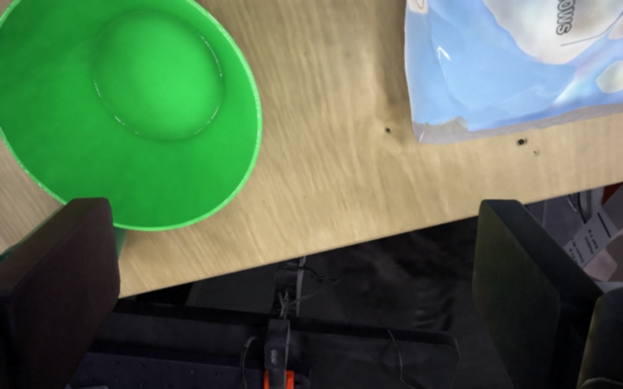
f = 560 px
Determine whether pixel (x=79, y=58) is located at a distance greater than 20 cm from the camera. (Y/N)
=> Y
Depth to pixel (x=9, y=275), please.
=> Pixel (x=9, y=275) is at a depth of 7.5 cm.
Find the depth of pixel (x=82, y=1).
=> The camera is separated from pixel (x=82, y=1) by 32.2 cm.
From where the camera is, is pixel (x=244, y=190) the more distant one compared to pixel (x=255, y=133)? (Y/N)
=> Y
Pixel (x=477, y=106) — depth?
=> The estimated depth of pixel (x=477, y=106) from the camera is 31.3 cm.
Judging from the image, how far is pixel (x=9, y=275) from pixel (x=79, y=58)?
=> Straight-line distance, pixel (x=9, y=275) to pixel (x=79, y=58): 32.0 cm.
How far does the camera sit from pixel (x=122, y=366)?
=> Pixel (x=122, y=366) lies at roughly 54.3 cm from the camera.
